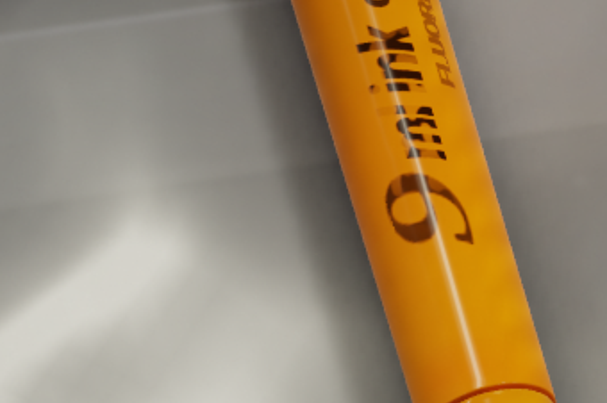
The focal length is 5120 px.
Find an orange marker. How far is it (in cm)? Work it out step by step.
Position in the image: (388, 74)
Endpoints: (349, 193), (483, 153)
Apparent size = sqrt((483 - 349)**2 + (193 - 153)**2) = 140 px
True size ~ 1.7 cm
Depth = focal length * true size / apparent size = 5120 * 1.7 / 140 = 62.2 cm
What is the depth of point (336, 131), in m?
0.637
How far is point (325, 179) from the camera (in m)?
0.647
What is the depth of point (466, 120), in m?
0.635
